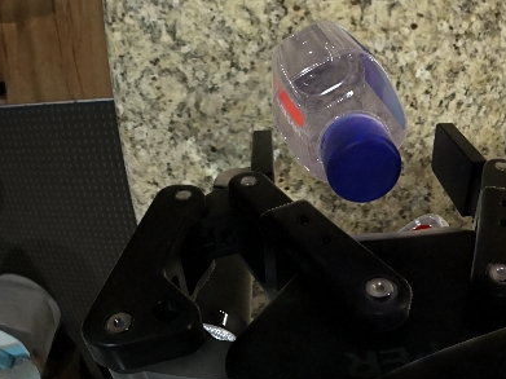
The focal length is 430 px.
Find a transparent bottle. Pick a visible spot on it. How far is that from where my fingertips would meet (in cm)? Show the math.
Where the fingertips would meet: pixel (351, 142), depth: about 17.3 cm
Transparent bottle: pixel (329, 87), depth: about 19.0 cm
Forward = object depth - fingertip depth = 19.0 - 17.3 = 1.7 cm
Right of the fingertips: about -0.7 cm
Down from the fingertips: about -2.4 cm
Distance = sqrt(forward^2 + right^2 + down^2) = sqrt(1.7^2 + (-0.7)^2 + (-2.4)^2) = 3.0 cm
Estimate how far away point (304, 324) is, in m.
0.076
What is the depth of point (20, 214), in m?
1.428
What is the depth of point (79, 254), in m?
1.507
